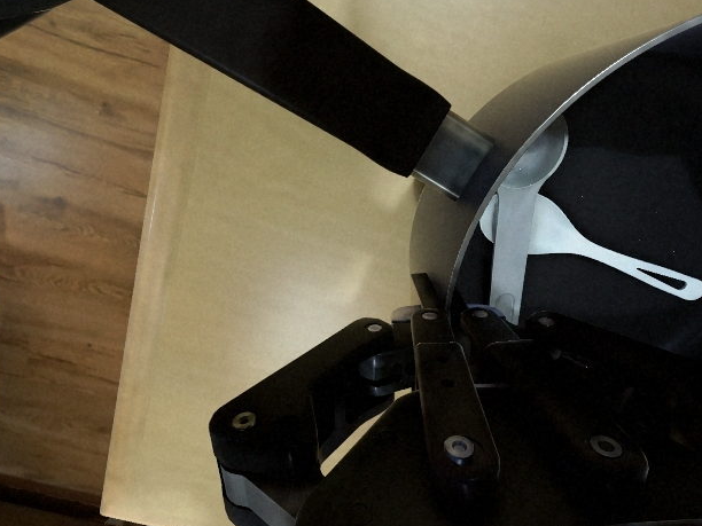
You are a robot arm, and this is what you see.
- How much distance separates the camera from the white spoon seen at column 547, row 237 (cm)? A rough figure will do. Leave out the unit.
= 21
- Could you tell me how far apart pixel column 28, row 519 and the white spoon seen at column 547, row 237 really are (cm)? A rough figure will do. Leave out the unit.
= 187
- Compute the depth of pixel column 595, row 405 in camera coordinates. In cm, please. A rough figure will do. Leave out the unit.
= 8
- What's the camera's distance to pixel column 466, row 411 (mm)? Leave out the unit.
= 76
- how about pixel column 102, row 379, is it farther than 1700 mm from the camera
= nope
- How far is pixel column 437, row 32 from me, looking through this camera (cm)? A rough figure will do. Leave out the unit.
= 22
